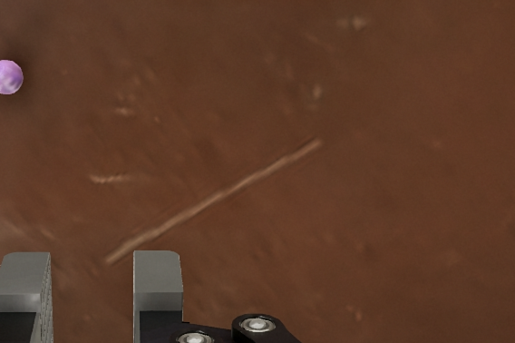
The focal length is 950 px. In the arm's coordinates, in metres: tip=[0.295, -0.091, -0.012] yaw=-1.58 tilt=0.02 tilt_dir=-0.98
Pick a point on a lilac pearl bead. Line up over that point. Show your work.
Lilac pearl bead: pixel (9, 72)
Going straight down, the gripper lands at: (97, 227)
Offset right in the picture ≈ -0.016 m
Offset up in the picture ≈ 0.034 m
Picture right, in the arm's axes = (cos(yaw), sin(yaw)) = (cos(-1.58), sin(-1.58)) = (-0.009, -1.000)
Picture up, in the arm's axes = (-sin(yaw), cos(yaw)) = (1.000, -0.009)
Move = offset right × picture right + offset up × picture up = -0.016 × (-0.009, -1.000) + 0.034 × (1.000, -0.009) = (0.034, 0.016) m
Goal = tip + move = (0.295, -0.091) + (0.034, 0.016) = (0.329, -0.075) m
Distance to move = √(0.034² + 0.016²) = 0.038 m
Already lined up (within 0.02 m)? 0.038 ≥ 0.02, so no
